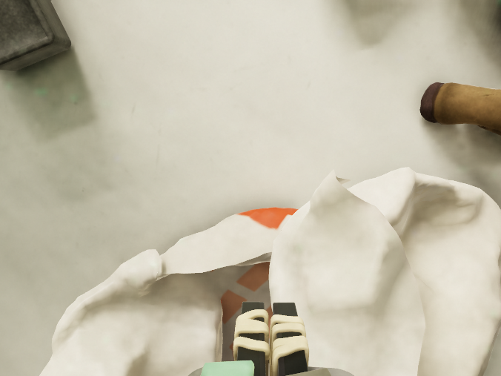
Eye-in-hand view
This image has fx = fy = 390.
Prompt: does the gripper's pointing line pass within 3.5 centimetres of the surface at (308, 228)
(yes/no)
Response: yes

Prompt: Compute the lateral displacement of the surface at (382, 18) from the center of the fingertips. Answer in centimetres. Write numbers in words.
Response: right nine centimetres

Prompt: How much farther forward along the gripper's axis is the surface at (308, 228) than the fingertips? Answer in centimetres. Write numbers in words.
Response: nine centimetres

